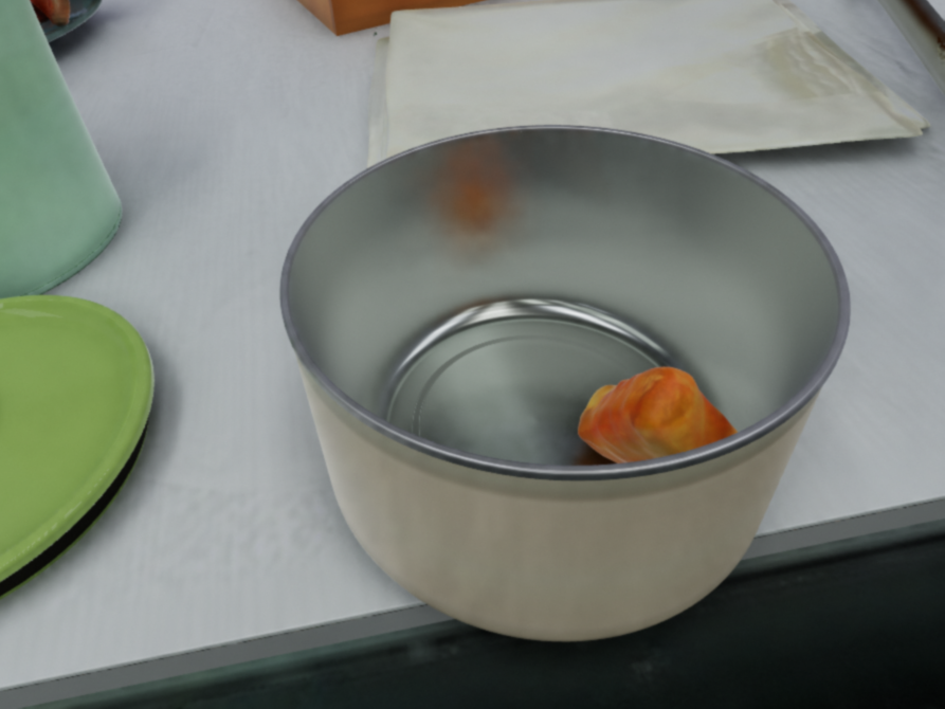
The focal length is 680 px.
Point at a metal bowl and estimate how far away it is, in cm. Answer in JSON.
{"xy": [560, 261], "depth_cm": 20.8}
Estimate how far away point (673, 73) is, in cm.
33.0
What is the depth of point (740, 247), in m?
0.166
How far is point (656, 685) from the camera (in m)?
0.152
